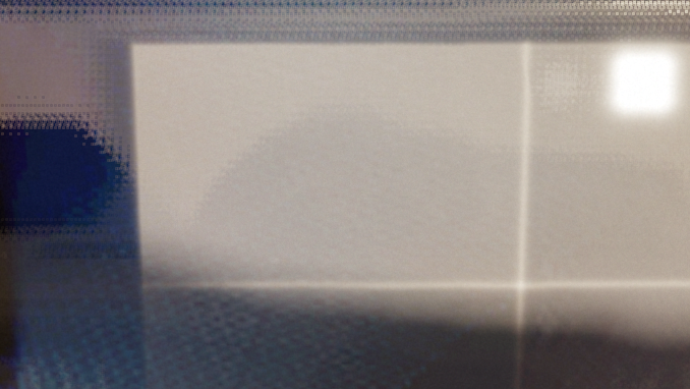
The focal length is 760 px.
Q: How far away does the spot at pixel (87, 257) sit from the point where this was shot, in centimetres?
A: 7
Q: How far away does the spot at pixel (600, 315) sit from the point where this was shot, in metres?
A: 0.07
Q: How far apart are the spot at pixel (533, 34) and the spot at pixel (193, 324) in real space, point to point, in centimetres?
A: 4
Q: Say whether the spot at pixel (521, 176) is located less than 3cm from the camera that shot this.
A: no
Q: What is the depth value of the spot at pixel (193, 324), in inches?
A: 3
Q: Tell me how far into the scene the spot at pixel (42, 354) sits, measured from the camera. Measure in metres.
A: 0.07
